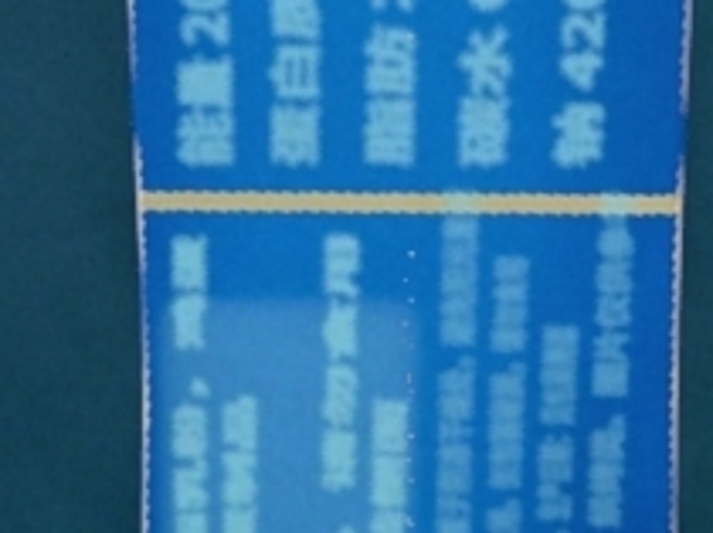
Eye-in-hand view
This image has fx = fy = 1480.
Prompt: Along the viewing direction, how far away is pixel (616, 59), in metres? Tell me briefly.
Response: The range from the camera to pixel (616, 59) is 0.125 metres.

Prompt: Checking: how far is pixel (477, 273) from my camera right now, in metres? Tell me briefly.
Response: The estimated depth of pixel (477, 273) from the camera is 0.127 metres.

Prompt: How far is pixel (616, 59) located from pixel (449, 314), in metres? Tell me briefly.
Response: A straight line from pixel (616, 59) to pixel (449, 314) would be 0.025 metres long.

